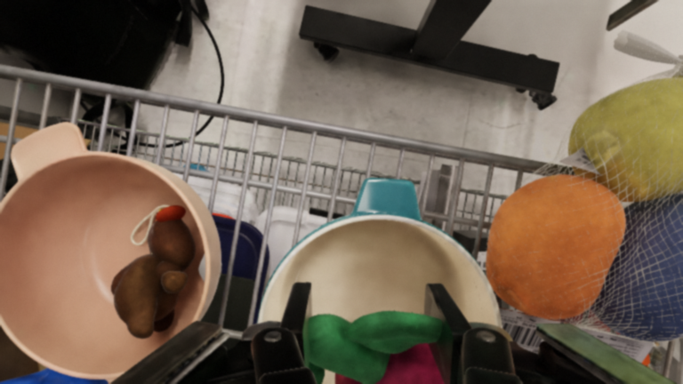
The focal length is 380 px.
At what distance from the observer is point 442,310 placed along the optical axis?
0.125m

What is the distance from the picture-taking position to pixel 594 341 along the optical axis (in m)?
0.095

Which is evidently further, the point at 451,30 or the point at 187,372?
the point at 451,30

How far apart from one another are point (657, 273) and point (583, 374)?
148mm

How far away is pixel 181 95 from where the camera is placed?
983 millimetres

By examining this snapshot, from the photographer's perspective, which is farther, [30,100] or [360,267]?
[30,100]

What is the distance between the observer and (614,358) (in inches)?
3.48

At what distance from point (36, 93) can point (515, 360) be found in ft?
3.653

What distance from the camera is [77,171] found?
0.714ft

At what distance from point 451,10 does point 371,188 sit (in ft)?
1.896

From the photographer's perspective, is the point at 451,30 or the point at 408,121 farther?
the point at 408,121

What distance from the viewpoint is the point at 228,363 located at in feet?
0.336

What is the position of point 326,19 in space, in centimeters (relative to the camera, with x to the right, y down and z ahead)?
(-3.4, -40.4, 87.9)

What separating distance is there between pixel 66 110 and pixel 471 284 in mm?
1121

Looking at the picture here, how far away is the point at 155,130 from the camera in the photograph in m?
0.985

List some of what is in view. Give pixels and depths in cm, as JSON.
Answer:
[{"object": "brown toy", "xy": [156, 300], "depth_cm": 19.9}]

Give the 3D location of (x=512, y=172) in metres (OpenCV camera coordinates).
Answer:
(0.447, -0.050, 0.984)

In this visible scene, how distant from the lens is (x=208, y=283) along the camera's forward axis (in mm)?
197
